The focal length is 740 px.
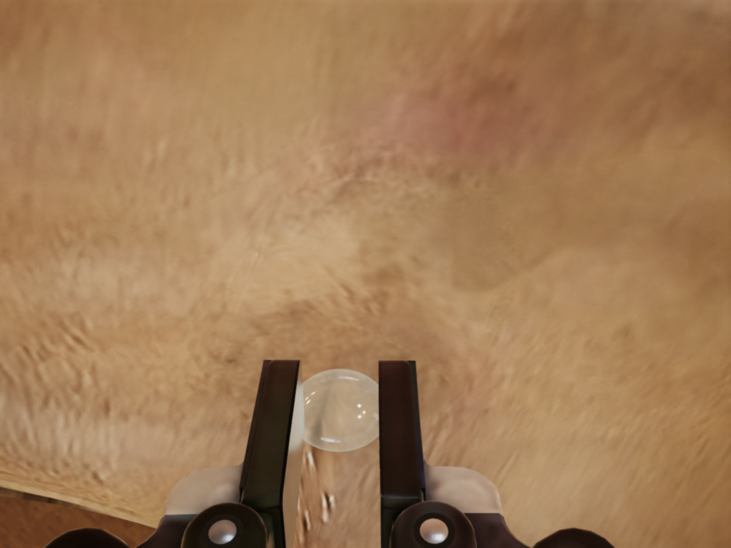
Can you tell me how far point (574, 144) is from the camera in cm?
16.1

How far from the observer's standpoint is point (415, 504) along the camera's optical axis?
0.361ft

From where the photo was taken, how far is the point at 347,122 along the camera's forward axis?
16.0cm

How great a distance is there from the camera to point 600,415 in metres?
0.198

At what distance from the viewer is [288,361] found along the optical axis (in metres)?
0.144

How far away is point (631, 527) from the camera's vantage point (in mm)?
198

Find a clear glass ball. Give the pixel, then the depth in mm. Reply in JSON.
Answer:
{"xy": [343, 401], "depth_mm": 141}

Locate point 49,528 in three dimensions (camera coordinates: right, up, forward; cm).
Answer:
(-10.1, -8.1, 23.5)

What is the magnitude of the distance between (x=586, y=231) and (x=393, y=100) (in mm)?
55

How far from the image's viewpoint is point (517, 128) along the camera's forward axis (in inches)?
6.25

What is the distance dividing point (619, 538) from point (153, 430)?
0.129 meters

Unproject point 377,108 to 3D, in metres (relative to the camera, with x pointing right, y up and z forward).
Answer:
(0.003, 0.036, 0.158)

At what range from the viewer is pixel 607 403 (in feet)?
0.646

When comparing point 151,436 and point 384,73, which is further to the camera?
point 151,436

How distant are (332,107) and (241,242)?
3.9 centimetres

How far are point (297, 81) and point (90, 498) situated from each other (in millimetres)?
140

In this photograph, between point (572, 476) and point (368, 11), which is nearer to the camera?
point (368, 11)

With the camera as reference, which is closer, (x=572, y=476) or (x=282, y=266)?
(x=282, y=266)
